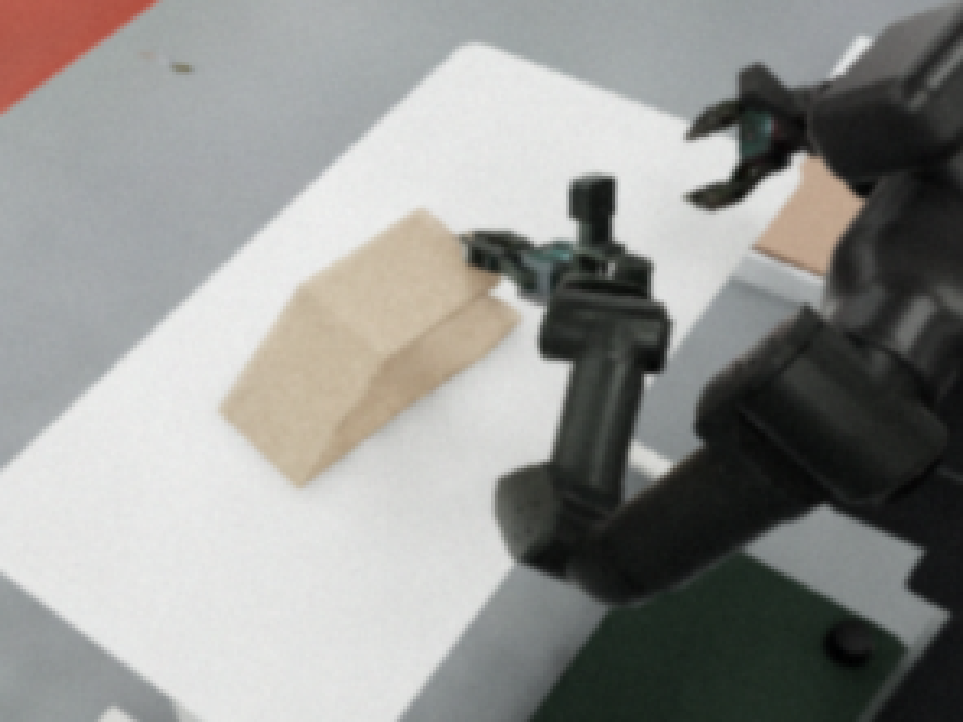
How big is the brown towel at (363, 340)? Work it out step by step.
Actual size ~ 35.5 cm
Edge pixels: (238, 431), (468, 265)
Size in pixels = sqrt((468 - 238)**2 + (431 - 265)**2) = 284 px
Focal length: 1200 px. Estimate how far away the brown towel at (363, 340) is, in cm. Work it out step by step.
Depth = focal length * actual size / size in pixels = 1200 * 35.5 / 284 = 150.0 cm
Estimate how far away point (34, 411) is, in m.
2.615
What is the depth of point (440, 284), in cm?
145.6
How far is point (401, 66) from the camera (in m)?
3.286
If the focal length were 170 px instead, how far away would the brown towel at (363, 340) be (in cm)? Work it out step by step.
Depth = focal length * actual size / size in pixels = 170 * 35.5 / 284 = 21.2 cm
